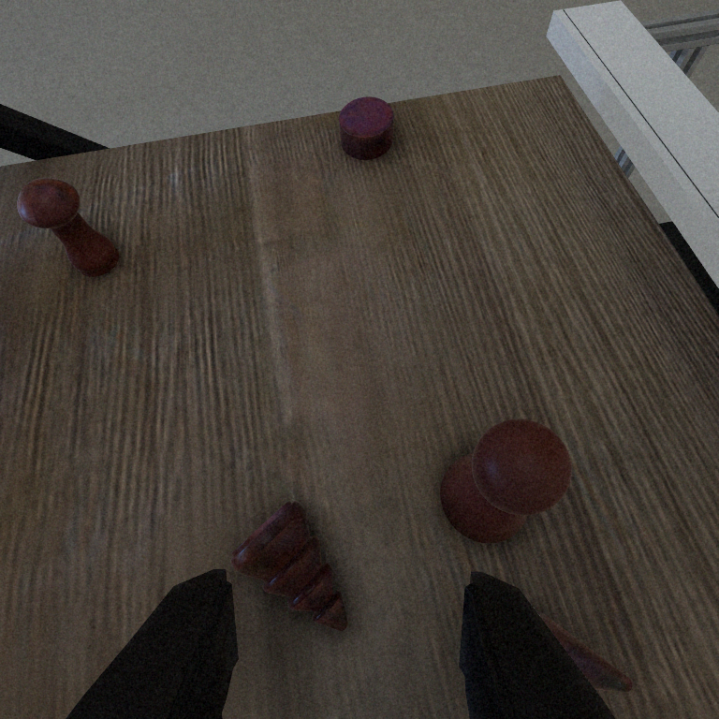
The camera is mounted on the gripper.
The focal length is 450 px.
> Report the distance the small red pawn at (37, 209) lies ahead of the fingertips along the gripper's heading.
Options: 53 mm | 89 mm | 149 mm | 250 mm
149 mm
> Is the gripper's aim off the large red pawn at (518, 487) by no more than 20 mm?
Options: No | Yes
No
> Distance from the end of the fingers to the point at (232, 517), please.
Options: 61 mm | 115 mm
115 mm
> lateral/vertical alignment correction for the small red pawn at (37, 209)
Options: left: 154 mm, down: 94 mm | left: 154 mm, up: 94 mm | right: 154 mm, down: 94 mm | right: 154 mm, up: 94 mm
left: 154 mm, up: 94 mm
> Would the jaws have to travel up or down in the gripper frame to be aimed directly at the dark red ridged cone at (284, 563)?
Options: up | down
down
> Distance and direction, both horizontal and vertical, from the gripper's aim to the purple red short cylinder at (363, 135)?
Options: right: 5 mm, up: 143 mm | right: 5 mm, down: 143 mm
right: 5 mm, up: 143 mm
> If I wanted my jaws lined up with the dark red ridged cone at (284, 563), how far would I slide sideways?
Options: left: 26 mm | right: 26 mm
left: 26 mm
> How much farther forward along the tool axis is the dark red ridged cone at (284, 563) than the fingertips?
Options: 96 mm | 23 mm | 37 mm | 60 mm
60 mm
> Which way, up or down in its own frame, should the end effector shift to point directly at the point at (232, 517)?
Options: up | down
down
